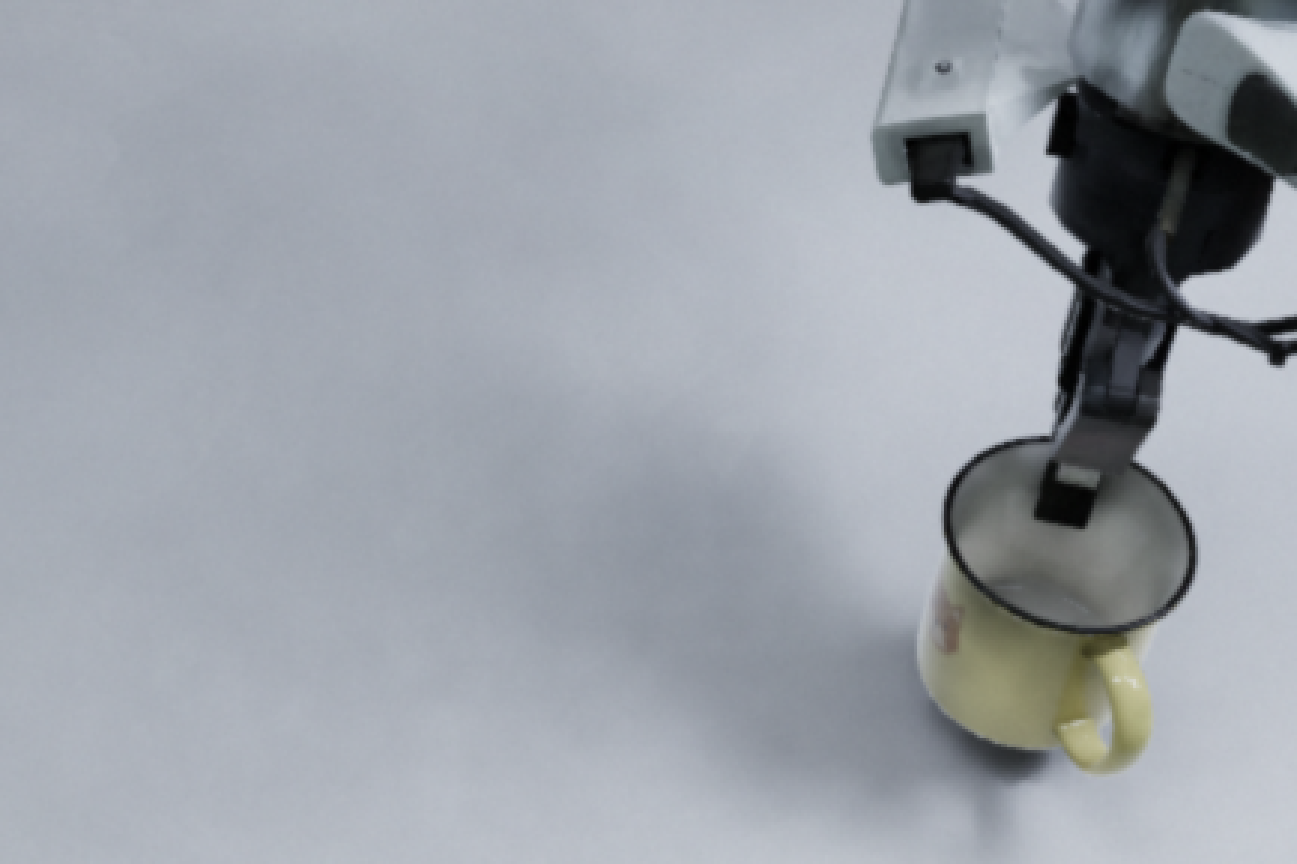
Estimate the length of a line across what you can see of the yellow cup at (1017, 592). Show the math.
True size ≈ 8.5 cm
Opposite edges: (936, 570), (1155, 630)
Size in the image = √((1155 - 936)² + (630 - 570)²) = 227 px
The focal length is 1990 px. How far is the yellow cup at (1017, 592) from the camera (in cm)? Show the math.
Depth = focal length · true size / size in the image = 1990 · 8.5 / 227 = 74.5 cm
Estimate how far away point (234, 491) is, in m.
0.842
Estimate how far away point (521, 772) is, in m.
0.774
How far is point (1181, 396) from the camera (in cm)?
95.3
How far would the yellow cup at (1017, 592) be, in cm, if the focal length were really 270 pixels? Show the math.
Depth = focal length · true size / size in the image = 270 · 8.5 / 227 = 10.1 cm
